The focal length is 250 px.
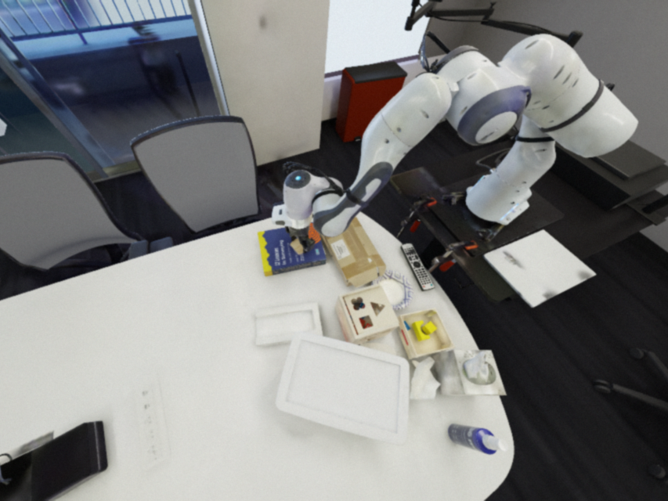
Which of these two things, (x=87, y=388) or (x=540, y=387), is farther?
(x=540, y=387)

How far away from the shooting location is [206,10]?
51.20 inches

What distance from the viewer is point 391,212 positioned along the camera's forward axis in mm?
2161

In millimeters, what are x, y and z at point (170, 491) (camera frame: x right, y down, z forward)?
(-426, 619, 583)

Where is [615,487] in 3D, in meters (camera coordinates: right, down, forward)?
(1.368, 1.180, 1.382)

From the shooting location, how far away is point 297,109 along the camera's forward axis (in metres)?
2.049

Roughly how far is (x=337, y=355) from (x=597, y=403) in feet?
5.941

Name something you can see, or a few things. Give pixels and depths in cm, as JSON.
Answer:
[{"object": "chair", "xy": [19, 208], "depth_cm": 83.1}, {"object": "crumpled white paper towel", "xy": [420, 382], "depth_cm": 74.4}, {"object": "tissue", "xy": [471, 369], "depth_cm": 68.1}, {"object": "black box", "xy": [66, 473], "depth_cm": 52.1}]

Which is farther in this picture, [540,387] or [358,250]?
[540,387]

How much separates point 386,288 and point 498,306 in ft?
4.214

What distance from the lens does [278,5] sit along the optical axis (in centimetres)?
145.7

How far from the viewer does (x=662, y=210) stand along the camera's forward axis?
1.129m

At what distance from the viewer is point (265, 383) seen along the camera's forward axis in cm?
73.7

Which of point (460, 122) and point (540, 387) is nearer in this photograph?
point (460, 122)

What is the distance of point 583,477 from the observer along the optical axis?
138.2 cm

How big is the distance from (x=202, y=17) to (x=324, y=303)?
183.1 cm

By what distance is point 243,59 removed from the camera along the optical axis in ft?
5.153

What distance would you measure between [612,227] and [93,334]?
6.232 feet
